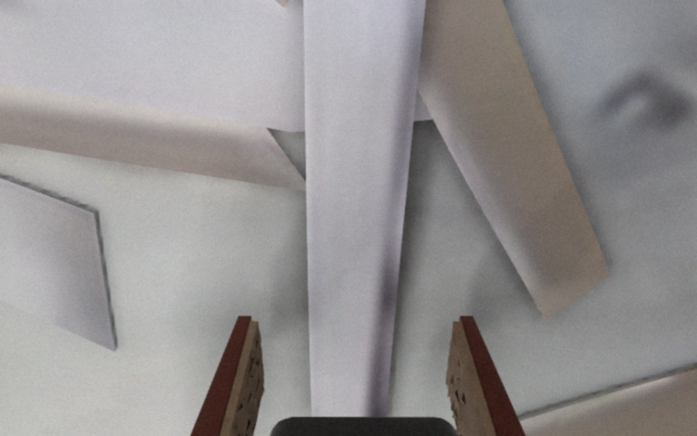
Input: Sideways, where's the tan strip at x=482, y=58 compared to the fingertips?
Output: About 2.9 centimeters to the right, I think.
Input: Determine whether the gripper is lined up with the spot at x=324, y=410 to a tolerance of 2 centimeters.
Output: No
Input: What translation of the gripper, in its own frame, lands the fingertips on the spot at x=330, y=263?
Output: Move 0.7 centimeters to the left, 2.3 centimeters up and 0.9 centimeters forward.
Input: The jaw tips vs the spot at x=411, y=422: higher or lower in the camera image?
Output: The jaw tips are higher in the camera image.
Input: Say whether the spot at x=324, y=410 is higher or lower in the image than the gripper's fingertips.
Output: In the image, the spot at x=324, y=410 appears lower than the gripper's fingertips.
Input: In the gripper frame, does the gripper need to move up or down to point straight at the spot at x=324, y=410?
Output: For pointing at the spot at x=324, y=410, the required vertical shift in the gripper frame is down.
